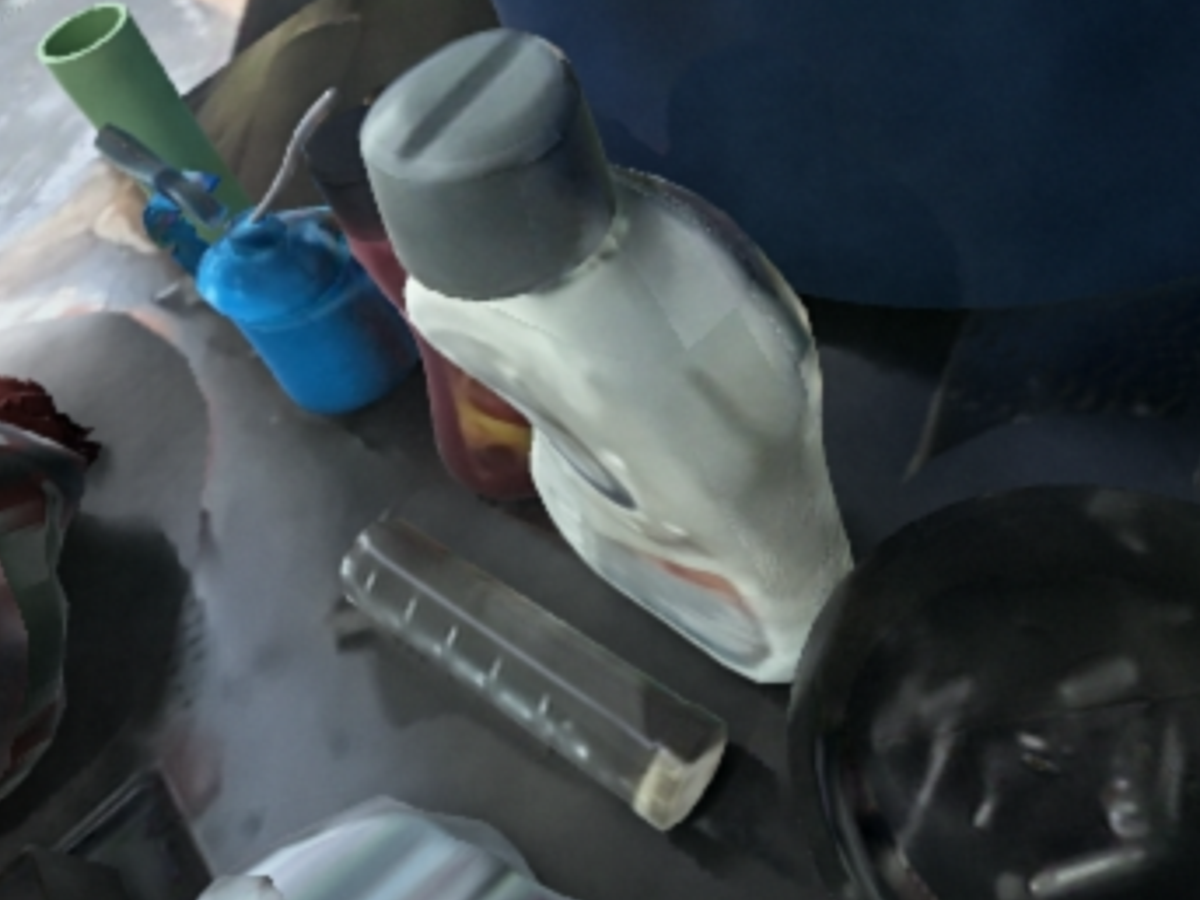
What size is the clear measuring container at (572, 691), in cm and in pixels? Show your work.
Real span ≈ 16.0 cm
Edges: (349, 546), (706, 784)
Apparent span = √((706 - 349)² + (784 - 546)²) = 429 px
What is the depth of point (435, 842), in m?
0.294
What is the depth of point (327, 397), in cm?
44.3
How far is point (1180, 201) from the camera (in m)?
0.304
